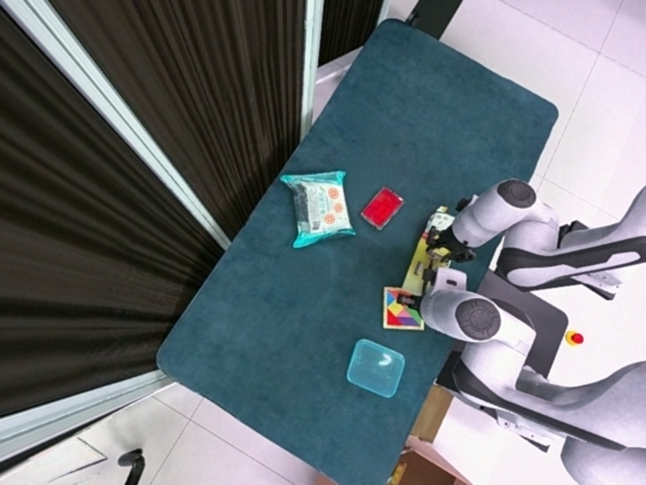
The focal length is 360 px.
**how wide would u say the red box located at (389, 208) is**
8.1 cm

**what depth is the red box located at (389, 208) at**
110.0 cm

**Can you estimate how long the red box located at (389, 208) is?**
12.4 cm

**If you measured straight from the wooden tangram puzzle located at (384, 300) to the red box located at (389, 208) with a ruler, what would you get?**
28.2 cm

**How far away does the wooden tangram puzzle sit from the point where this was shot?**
104.5 cm

